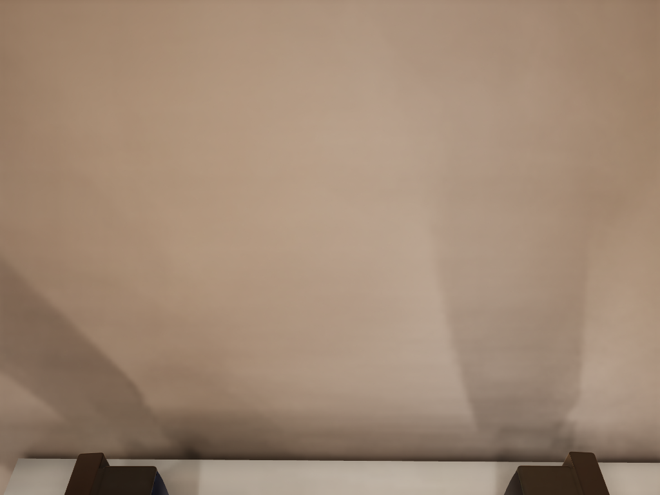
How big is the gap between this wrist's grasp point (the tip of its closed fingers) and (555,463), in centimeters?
5.0

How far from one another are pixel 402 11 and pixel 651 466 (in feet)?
0.389

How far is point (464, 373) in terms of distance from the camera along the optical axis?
10.2 centimetres

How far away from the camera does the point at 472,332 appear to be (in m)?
0.093

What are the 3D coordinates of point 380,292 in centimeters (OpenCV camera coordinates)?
(0.8, 0.7, 8.6)

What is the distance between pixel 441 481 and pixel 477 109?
0.294 feet

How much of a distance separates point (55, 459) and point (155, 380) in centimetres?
4.3

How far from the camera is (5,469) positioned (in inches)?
5.24

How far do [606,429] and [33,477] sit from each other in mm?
123

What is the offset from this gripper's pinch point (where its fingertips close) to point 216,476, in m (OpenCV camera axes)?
(-0.026, 0.011, 0.003)

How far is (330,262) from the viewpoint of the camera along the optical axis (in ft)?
0.267

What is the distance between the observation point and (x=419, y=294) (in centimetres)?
8.6

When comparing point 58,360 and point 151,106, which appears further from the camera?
point 58,360

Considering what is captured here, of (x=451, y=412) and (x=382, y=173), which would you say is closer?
(x=382, y=173)

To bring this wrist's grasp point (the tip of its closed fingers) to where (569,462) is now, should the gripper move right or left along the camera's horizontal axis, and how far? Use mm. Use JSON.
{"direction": "right", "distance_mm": 44}

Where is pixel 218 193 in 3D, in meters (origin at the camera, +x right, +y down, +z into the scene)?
(-0.014, -0.007, 0.072)

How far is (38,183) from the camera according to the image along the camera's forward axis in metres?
0.071

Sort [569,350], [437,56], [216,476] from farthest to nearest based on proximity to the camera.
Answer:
1. [216,476]
2. [569,350]
3. [437,56]

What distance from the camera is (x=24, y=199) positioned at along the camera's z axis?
7.3cm

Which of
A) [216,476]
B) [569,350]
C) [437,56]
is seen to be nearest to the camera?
[437,56]

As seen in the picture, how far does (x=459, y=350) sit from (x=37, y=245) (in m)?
0.068

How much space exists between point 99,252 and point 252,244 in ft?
0.073

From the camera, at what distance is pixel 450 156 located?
68 mm

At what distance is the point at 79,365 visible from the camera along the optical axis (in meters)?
0.101

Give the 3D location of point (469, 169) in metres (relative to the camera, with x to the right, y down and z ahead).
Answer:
(0.017, -0.010, 0.069)
